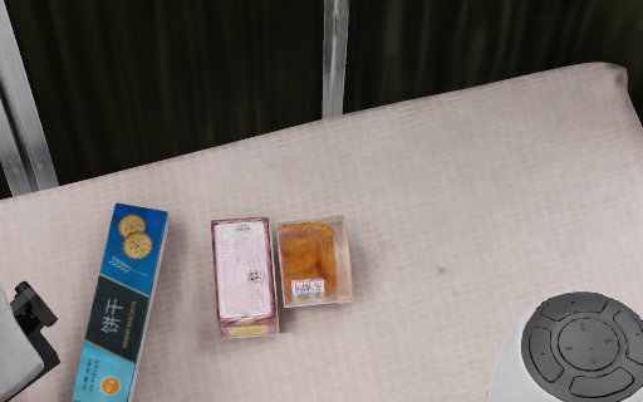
What's the straight distance from pixel (x=510, y=336) over to pixel (x=45, y=314) in feet?
Answer: 1.9 feet
Is the pink-purple box at (x=234, y=271) more distant from the camera than 8 feet?
Answer: no
which is nearer, pixel (x=10, y=393) or pixel (x=155, y=255)
Answer: pixel (x=10, y=393)
Say the depth of the blue cookie box at (x=112, y=310). Answer in feet.
Answer: 4.8 feet
distance from the blue cookie box at (x=112, y=310) to the pink-purple box at (x=234, y=271) in feet?
Answer: 0.4 feet
